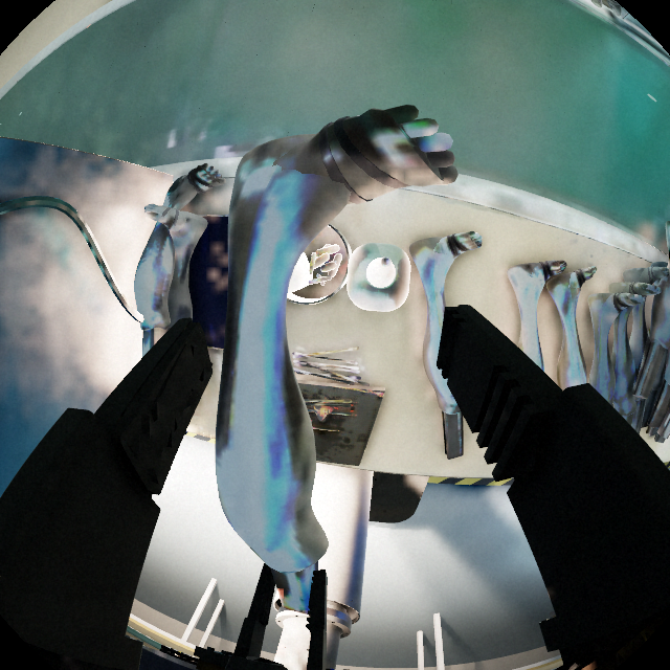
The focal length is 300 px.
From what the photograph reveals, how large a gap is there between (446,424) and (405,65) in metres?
0.42

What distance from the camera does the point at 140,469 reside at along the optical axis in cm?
3.6

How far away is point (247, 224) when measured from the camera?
8.4 centimetres

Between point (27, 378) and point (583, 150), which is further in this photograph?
point (583, 150)

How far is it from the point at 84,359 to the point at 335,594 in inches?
19.82

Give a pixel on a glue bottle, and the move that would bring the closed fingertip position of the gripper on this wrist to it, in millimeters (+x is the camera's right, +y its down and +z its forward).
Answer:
(364, 290), offset (26, -38, 173)

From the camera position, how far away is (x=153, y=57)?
0.26 metres

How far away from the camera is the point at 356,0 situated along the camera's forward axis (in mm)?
217

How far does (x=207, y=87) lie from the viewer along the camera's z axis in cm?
27.1

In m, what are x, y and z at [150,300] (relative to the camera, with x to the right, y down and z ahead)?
(-0.189, -0.035, 0.266)

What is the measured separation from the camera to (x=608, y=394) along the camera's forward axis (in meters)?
0.26

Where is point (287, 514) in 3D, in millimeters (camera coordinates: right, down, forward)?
(-19, 71, 103)

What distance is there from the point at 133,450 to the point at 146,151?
0.44m

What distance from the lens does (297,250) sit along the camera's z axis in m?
0.09

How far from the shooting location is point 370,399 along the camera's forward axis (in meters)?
0.33

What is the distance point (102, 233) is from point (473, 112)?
40.6 centimetres

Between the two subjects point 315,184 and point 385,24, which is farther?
point 385,24

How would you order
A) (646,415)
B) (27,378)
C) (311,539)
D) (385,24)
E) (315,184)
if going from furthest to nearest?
(646,415), (385,24), (27,378), (311,539), (315,184)
